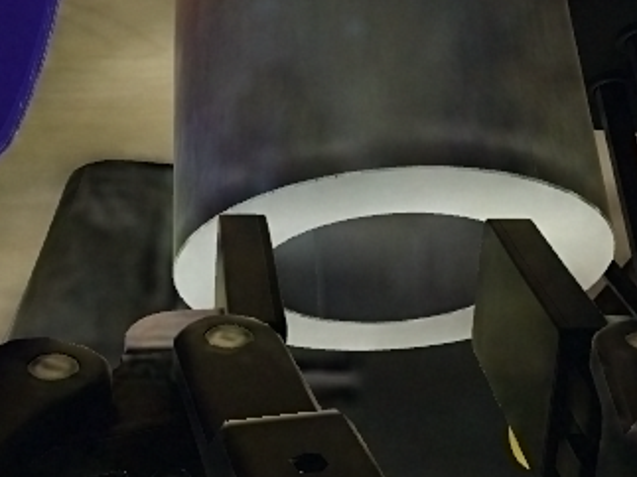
Give the depth of the spot at (x=131, y=93) relative to the camera.
a) 97.6 cm
b) 10.8 cm
c) 46.9 cm
d) 22.6 cm
Answer:
c) 46.9 cm
Camera-to-spot at (x=170, y=316) range?
a) 62.9 cm
b) 37.9 cm
c) 13.8 cm
d) 22.9 cm
Answer:
c) 13.8 cm
I need to know which is nearer the camera, the spot at (x=529, y=160) or the spot at (x=91, y=54).
a) the spot at (x=91, y=54)
b) the spot at (x=529, y=160)
Answer:
b) the spot at (x=529, y=160)
Report the depth value at the spot at (x=466, y=144).
a) 12.0 cm
b) 42.8 cm
c) 22.7 cm
d) 6.4 cm
Answer:
c) 22.7 cm
Give an estimate of the distance between the spot at (x=472, y=259) and the spot at (x=529, y=160).
a) 6.5 cm
b) 4.3 cm
Answer:
a) 6.5 cm
Let me know the depth of the spot at (x=472, y=259).
a) 11.7 cm
b) 7.4 cm
c) 18.5 cm
d) 29.3 cm
Answer:
d) 29.3 cm
Depth to the spot at (x=395, y=111), please.
a) 39.3 cm
b) 22.8 cm
Answer:
b) 22.8 cm
